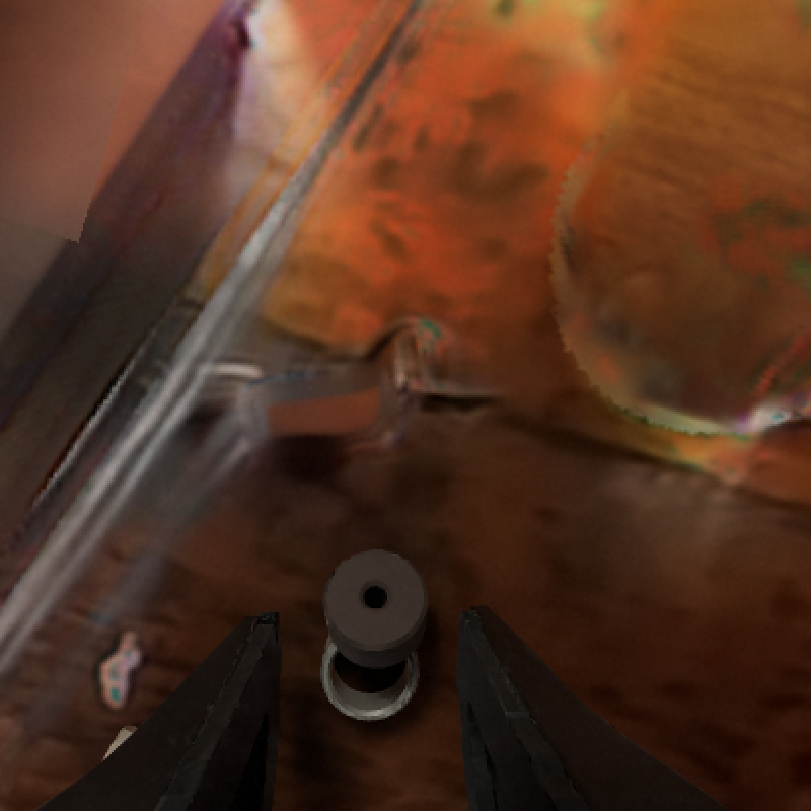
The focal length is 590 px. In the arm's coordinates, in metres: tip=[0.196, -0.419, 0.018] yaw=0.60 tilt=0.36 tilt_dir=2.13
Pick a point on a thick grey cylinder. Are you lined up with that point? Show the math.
Thick grey cylinder: at (349, 593)
Where the gripper would land: (367, 619)
Error right in the picture ≈ -0.003 m
Error up in the picture ≈ 0.006 m
Picture right, in the arm's axes = (cos(yaw), sin(yaw)) = (cos(0.60), sin(0.60)) = (0.825, 0.565)
Picture up, in the arm's axes = (-sin(yaw), cos(yaw)) = (-0.565, 0.825)
Move = error right × picture right + error up × picture up = -0.003 × (0.825, 0.565) + 0.006 × (-0.565, 0.825) = (-0.006, 0.003) m
New position = tip + move = (0.196, -0.419) + (-0.006, 0.003) = (0.190, -0.416) m
Length of the move = √((-0.006)² + 0.003²) = 0.007 m
Lined up (within 0.02 m)? 0.007 < 0.02, so yes
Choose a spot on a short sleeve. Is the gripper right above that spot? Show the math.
Short sleeve: at (335, 692)
Where the gripper would land: (367, 619)
Error right in the picture ≈ -0.006 m
Error up in the picture ≈ -0.014 m
Picture right, in the arm's axes = (cos(yaw), sin(yaw)) = (cos(0.60), sin(0.60)) = (0.825, 0.565)
Picture up, in the arm's axes = (-sin(yaw), cos(yaw)) = (-0.565, 0.825)
Move = error right × picture right + error up × picture up = -0.006 × (0.825, 0.565) + (-0.014) × (-0.565, 0.825) = (0.003, -0.015) m
New position = tip + move = (0.196, -0.419) + (0.003, -0.015) = (0.199, -0.434) m
Length of the move = √(0.003² + (-0.015)²) = 0.015 m
Lined up (within 0.02 m)? 0.015 < 0.02, so yes
